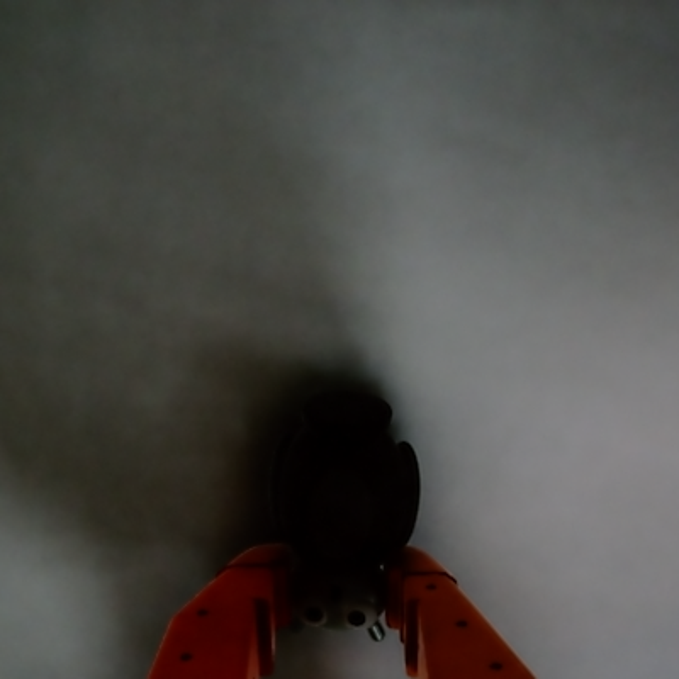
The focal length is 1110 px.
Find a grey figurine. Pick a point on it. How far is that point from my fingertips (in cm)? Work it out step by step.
Where the fingertips would meet: at (300, 558), depth ≈ 18.0 cm
Grey figurine: at (357, 484), depth ≈ 16.1 cm
Ahead = object depth - fingertip depth = 16.1 - 18.0 = -1.9 cm
Right of the fingertips ≈ 0.9 cm
Down from the fingertips ≈ -1.4 cm
Distance = √(ahead² + right² + down²) = √((-1.9)² + 0.9² + (-1.4)²) = 2.5 cm
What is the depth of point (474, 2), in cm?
14.7
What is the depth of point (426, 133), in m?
0.154
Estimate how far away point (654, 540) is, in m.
0.184
